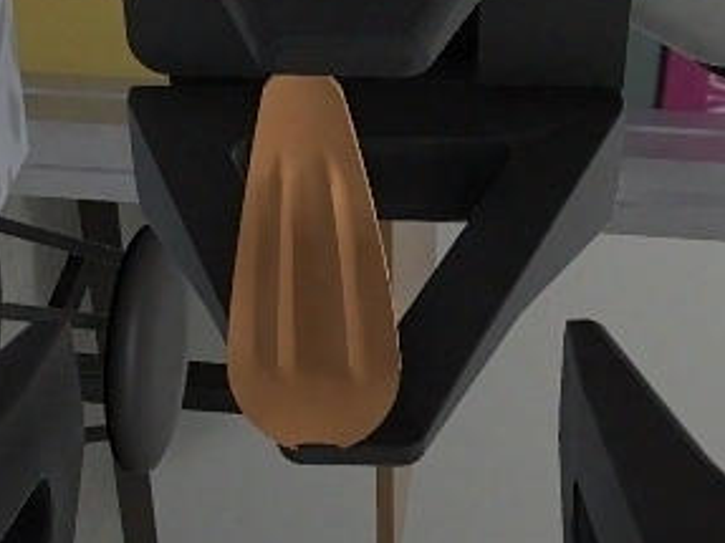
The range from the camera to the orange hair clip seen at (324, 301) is one hundred seventy-five millimetres.
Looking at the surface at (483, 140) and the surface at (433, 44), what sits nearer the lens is the surface at (433, 44).
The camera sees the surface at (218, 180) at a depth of two hundred twenty-three millimetres.
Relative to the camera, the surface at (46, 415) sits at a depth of one hundred forty-nine millimetres.
